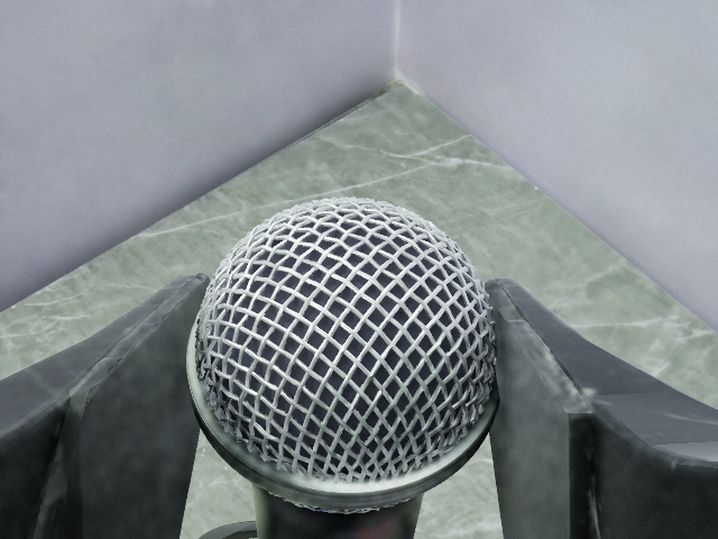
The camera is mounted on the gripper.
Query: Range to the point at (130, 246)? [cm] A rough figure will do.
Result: 84 centimeters
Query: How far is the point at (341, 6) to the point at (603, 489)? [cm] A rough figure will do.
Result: 85 centimeters
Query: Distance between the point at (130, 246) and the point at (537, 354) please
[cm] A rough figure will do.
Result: 78 centimeters
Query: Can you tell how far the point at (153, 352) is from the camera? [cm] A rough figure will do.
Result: 11 centimeters
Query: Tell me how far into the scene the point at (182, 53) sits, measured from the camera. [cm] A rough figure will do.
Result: 77 centimeters
